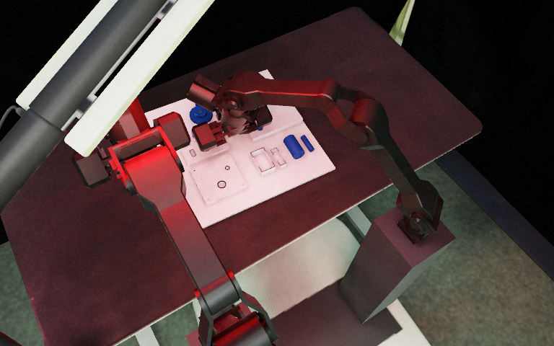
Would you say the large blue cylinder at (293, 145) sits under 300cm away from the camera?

yes

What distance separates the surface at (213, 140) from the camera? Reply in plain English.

Estimated at 99.8cm.

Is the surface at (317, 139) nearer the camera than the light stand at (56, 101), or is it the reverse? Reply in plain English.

The light stand at (56, 101).

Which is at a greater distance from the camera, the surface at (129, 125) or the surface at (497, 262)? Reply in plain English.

The surface at (497, 262) is deeper.

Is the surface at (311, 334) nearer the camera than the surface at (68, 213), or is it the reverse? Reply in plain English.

It's the surface at (68, 213).

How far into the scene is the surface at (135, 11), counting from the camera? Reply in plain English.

Roughly 47.2cm.

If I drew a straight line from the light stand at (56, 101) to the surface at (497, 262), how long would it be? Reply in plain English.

Best guess: 195.8cm.

